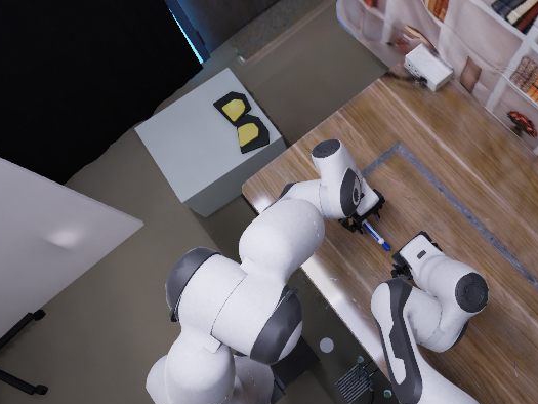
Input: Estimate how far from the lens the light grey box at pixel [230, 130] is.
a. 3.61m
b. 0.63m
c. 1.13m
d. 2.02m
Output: d. 2.02m
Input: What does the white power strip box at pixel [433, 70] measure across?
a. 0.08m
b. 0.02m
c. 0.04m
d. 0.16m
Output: a. 0.08m
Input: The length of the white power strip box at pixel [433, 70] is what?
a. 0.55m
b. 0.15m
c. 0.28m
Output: b. 0.15m
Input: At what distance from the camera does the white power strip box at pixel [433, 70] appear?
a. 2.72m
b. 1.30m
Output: b. 1.30m
